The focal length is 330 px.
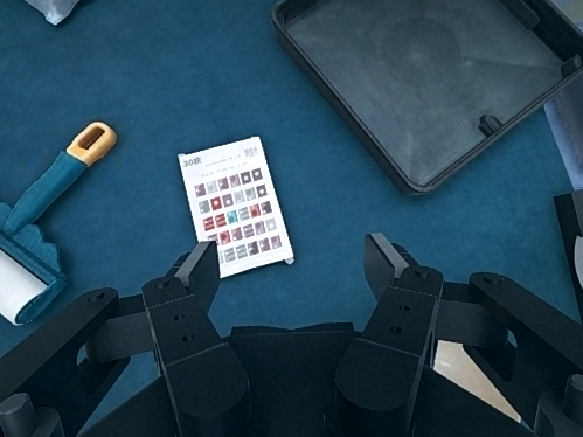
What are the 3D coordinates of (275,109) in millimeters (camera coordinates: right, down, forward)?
(-21, -136, 397)

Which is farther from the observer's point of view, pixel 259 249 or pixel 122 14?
pixel 122 14

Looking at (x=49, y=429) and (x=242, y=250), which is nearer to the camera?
(x=49, y=429)

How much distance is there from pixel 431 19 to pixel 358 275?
341 millimetres

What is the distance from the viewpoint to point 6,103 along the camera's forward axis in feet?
1.28

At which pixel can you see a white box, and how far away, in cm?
[245,222], 36.2 cm

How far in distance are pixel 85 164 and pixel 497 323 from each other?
0.41 m

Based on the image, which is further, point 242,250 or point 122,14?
point 122,14

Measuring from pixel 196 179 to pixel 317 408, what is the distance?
0.34 meters

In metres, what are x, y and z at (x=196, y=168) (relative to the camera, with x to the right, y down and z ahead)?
(-0.109, -0.058, 0.368)

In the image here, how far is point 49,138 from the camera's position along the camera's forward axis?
385 millimetres

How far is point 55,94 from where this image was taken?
0.39 metres

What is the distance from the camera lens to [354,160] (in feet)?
1.28

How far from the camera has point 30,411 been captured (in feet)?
0.21

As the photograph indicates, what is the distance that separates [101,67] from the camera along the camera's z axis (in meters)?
0.40

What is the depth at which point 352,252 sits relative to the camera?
37.8cm

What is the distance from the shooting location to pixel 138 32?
40.6cm

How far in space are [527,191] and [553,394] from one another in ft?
1.31

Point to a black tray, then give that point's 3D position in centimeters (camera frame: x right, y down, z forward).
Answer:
(429, 96), at (17.0, -15.2, 40.1)
